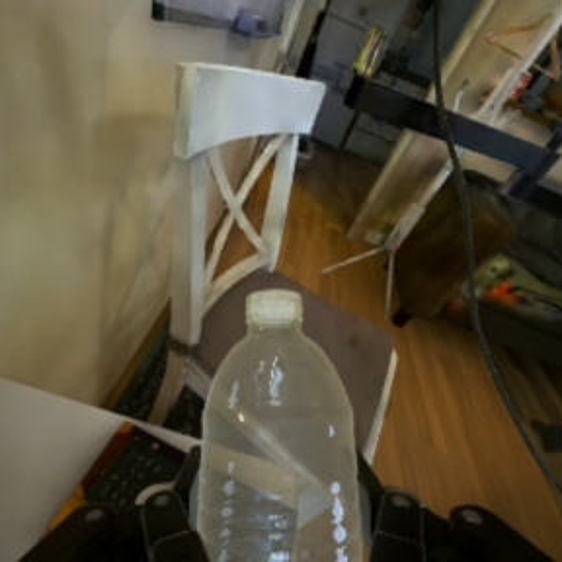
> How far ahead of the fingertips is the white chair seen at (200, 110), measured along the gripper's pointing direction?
0.210 m
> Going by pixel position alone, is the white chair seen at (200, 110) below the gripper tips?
no
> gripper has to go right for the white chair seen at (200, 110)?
no
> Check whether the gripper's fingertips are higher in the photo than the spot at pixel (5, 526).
yes
